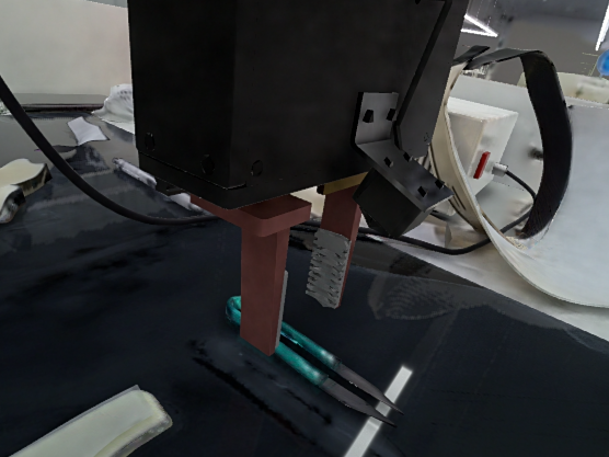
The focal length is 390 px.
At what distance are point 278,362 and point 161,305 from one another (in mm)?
77

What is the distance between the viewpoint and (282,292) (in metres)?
0.163

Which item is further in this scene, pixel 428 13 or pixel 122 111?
pixel 122 111

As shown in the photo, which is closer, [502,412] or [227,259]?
[502,412]

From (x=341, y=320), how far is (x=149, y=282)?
121mm

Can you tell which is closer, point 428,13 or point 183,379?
point 428,13

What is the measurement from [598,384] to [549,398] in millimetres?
44

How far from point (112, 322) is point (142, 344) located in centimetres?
2.4

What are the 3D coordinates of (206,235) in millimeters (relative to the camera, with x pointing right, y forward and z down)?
(-78, 306, 6)

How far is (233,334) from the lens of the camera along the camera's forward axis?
0.692ft

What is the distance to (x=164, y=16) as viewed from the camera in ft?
0.326

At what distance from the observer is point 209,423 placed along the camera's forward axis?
160mm

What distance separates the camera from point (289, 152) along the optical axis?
0.115m

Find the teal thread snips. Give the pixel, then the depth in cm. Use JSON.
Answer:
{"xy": [298, 365], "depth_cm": 19.2}

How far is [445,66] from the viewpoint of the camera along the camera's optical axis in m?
0.184

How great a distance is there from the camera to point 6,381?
16.1cm

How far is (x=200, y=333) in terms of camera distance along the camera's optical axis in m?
0.207

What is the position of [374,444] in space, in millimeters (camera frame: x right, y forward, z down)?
(30, 166, 94)
